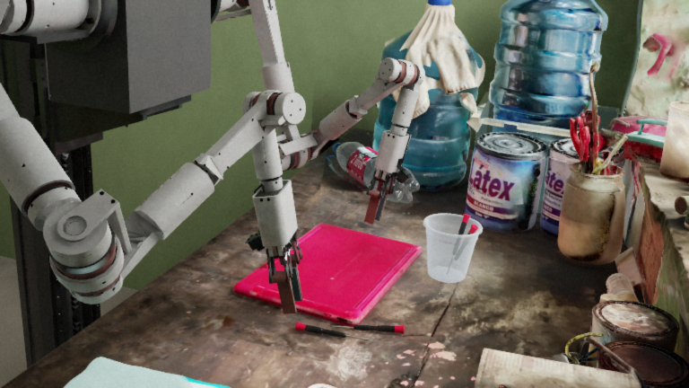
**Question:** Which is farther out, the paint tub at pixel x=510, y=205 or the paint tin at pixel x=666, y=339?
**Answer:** paint tub

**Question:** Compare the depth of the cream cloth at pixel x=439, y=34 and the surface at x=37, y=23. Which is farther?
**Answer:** cream cloth at pixel x=439, y=34

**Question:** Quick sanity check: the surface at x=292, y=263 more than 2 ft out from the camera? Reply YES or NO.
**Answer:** YES.

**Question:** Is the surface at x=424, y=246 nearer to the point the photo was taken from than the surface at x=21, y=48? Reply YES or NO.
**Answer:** NO.

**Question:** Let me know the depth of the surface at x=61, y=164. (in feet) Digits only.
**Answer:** 4.7

